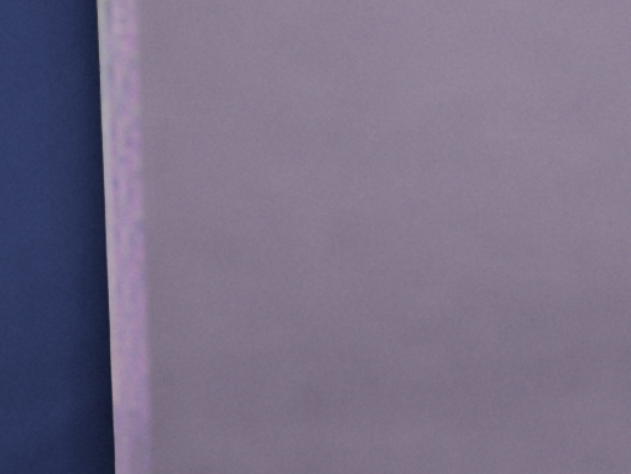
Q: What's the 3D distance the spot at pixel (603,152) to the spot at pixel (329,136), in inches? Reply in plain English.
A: The Euclidean distance from the spot at pixel (603,152) to the spot at pixel (329,136) measures 0.9 in.
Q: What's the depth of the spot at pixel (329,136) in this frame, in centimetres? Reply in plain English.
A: The spot at pixel (329,136) sits 8.8 cm from the camera.
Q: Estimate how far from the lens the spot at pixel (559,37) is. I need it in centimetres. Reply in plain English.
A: In camera coordinates, the spot at pixel (559,37) has a depth of 8.3 cm.
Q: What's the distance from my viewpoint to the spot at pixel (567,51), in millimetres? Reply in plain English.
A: In this image, the depth of the spot at pixel (567,51) is roughly 84 mm.
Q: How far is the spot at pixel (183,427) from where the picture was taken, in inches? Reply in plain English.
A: The range from the camera to the spot at pixel (183,427) is 3.7 in.
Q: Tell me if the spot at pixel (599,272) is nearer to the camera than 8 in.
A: yes
